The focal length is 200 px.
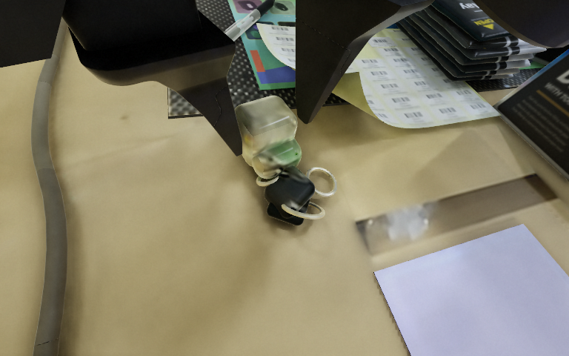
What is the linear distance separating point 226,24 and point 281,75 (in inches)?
4.08

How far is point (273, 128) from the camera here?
0.111 metres

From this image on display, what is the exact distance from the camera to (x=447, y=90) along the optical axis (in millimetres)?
212

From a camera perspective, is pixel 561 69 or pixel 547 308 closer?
pixel 547 308

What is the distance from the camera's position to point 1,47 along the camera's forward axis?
0.026 meters

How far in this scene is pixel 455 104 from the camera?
0.663 feet

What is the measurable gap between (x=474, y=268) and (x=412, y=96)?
0.158 metres

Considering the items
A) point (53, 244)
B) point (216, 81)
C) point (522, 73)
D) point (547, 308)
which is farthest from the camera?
point (522, 73)

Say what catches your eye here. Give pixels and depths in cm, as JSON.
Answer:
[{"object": "barcode label sheet", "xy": [419, 95], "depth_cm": 20.1}, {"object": "stacked black pouch", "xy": [421, 38], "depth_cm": 24.0}, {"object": "pen", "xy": [234, 29], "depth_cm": 20.2}]

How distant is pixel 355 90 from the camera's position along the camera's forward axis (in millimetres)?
124

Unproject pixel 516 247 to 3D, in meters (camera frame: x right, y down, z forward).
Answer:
(0.158, 0.047, 0.134)

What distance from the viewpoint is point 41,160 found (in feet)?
0.348

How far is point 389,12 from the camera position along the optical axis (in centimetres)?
7.1

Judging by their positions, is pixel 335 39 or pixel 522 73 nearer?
pixel 335 39

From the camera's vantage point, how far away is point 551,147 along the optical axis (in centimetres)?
17.9

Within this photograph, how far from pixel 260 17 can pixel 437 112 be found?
0.224 meters

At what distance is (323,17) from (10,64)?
104 mm

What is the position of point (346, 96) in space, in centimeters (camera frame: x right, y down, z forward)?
(4.4, -5.8, 14.0)
